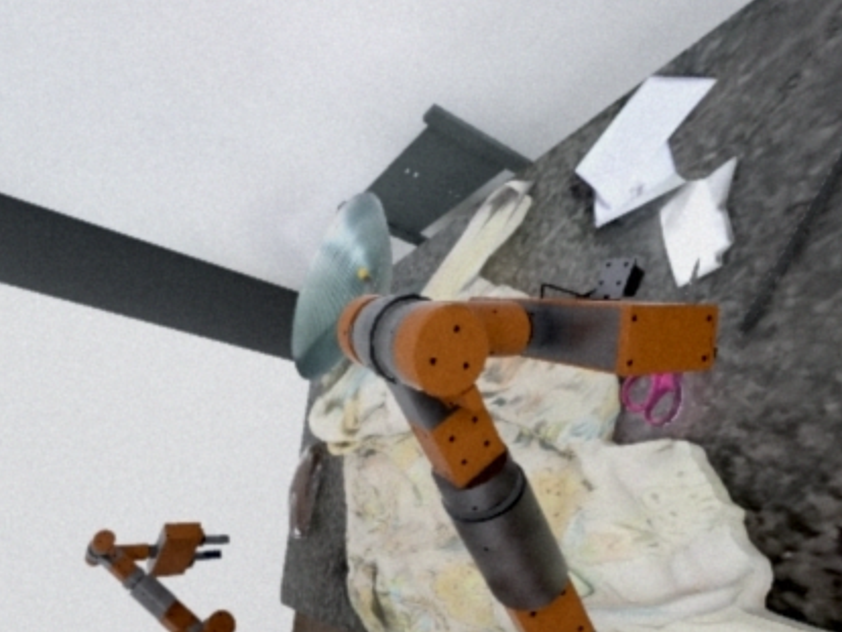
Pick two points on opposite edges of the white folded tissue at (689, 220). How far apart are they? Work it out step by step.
True size ≈ 7.6 cm
Edge pixels: (661, 219), (730, 222)
Size in pixels = √((730 − 661)² + (222 − 219)²) = 69 px
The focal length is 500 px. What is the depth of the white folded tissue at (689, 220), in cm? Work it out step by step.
Distance = focal length × true size ÷ size in pixels = 500 × 7.6 ÷ 69 = 55.1 cm
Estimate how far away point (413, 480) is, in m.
0.848
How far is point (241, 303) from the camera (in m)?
2.032
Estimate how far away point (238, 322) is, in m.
2.222
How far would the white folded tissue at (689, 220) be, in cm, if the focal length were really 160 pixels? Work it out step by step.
Distance = focal length × true size ÷ size in pixels = 160 × 7.6 ÷ 69 = 17.6 cm
